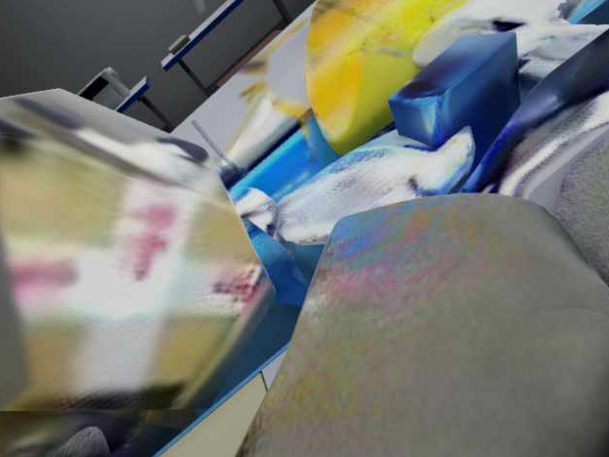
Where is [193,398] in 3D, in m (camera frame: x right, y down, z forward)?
(-0.097, 0.149, 0.271)

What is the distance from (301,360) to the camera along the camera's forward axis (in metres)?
0.153

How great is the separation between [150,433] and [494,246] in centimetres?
38.7

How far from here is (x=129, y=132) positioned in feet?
0.975

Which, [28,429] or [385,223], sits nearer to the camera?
[385,223]

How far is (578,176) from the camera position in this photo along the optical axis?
19.4cm

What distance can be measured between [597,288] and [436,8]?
0.507 m

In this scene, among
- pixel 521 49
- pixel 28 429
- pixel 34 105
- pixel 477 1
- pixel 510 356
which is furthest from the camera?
pixel 477 1

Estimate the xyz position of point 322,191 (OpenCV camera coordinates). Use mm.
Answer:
(20, -41, 367)

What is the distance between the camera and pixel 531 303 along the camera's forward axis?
98 millimetres

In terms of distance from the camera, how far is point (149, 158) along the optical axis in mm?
247

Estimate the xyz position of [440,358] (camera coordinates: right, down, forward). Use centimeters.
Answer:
(4.5, 4.4, 10.5)

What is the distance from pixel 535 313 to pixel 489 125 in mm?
259

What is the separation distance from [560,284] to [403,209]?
0.081 meters

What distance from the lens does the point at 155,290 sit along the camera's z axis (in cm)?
22.4

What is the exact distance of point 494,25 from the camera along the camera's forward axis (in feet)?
1.174

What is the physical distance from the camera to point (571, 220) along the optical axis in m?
0.180

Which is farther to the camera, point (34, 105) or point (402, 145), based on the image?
point (402, 145)

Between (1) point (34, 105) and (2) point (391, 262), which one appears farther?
(1) point (34, 105)

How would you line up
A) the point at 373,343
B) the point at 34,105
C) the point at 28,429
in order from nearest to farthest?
1. the point at 373,343
2. the point at 34,105
3. the point at 28,429

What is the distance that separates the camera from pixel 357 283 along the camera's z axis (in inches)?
5.96

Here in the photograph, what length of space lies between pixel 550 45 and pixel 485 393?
35.1 cm

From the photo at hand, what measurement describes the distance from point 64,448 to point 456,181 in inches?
15.79
